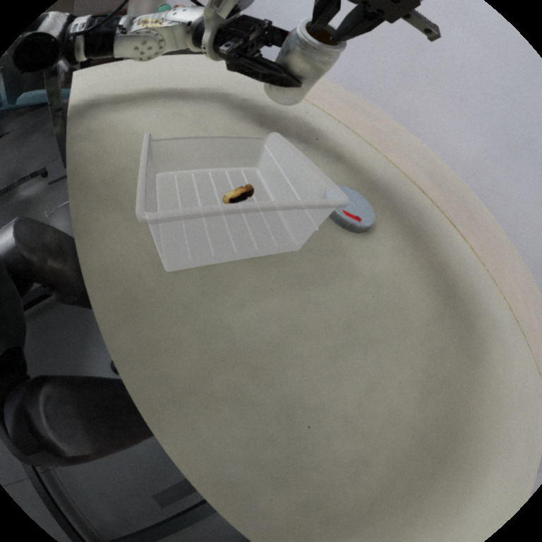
Input: In three-dimensional space, how far apart are the clear plastic box at pixel <202, 164> and the spot at pixel <125, 461> (mm)?
Output: 928
Input: What's the distance to the clear plastic box at pixel <202, 164> from the camera position (mm)?
Output: 167
Input: How far into the scene is the spot at pixel <275, 486>, counting from the camera (mm)?
Output: 78
Input: camera-to-spot at pixel <221, 65> minus camera-to-spot at pixel <500, 303> (mm)?
Output: 195
Input: Which lies at a shorter distance from the camera: the spot at pixel <329, 73> or the spot at pixel <125, 461>?
Output: spot at pixel <125, 461>
Input: Say how far the spot at pixel <275, 486> is from the spot at pixel <90, 343>. Give it in mm.
Output: 938
